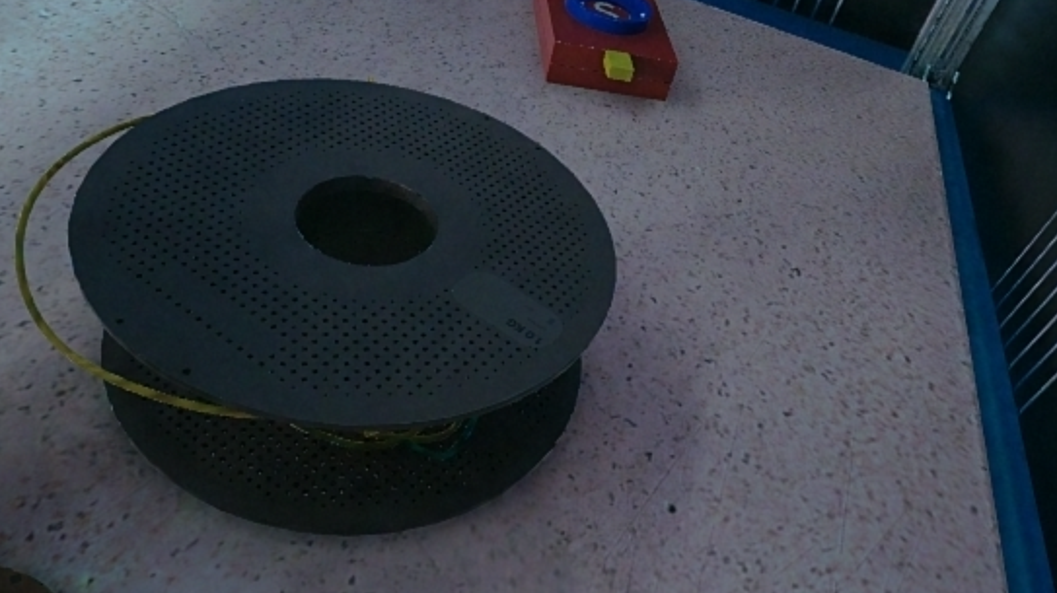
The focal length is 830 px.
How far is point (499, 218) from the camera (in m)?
0.343
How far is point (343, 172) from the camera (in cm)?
33.9
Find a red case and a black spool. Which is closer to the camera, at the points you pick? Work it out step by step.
Red case: pixel (565, 35), depth ≈ 54.9 cm
Black spool: pixel (185, 232), depth ≈ 29.5 cm
Depths: 29.5 < 54.9
Closer to the camera: black spool
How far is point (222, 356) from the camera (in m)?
0.263
